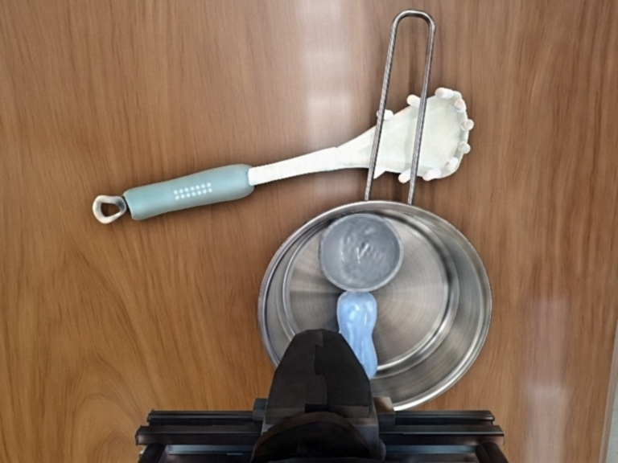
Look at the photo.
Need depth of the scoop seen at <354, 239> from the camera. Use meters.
0.182m
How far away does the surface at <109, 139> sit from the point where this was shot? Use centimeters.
17.9cm
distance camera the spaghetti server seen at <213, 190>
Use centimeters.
17.2cm
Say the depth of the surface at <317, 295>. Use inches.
7.5in
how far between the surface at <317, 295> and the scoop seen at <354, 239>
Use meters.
0.033m
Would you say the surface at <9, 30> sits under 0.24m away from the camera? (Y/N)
Y
